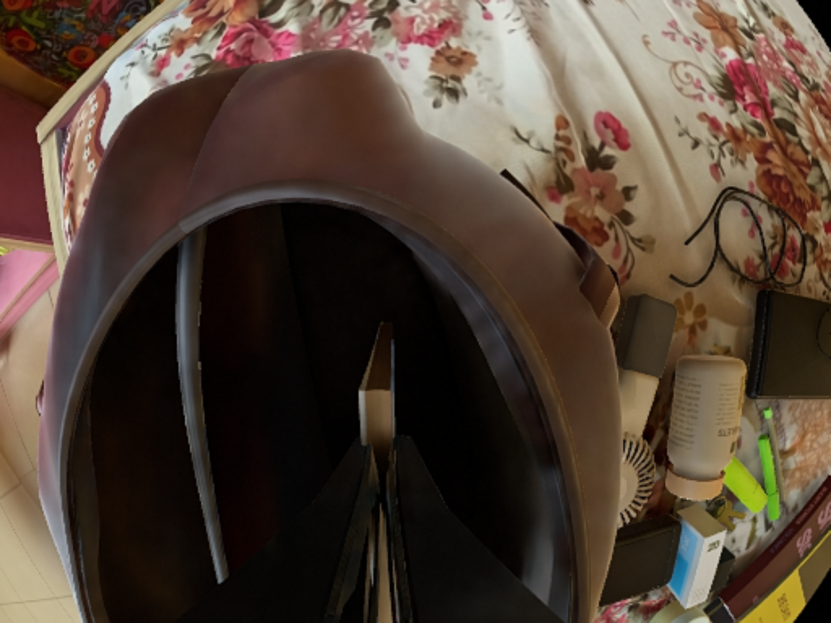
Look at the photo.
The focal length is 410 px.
Input: By how much should the gripper move forward to bring its tips level with the green pen at [771, 487], in centimeters?
Output: 7.1
Input: Does the supplement bottle at [700, 456] lie on the left-hand or right-hand side of the gripper?
Output: right
Input: Is the supplement bottle at [700, 456] still farther away than 15 centimeters along the line the tool tip is pointing?
Output: nope
Input: I'm trying to aim at the green pen at [771, 487] — tell me the sideways and up/down shift. (in centimeters) Count right and down as positive.
Output: (35.5, 18.9)
Input: how far is the supplement bottle at [700, 456] off the gripper line vertically in the hand cam
(in centimeters) Count down as positive.
Output: 11.2
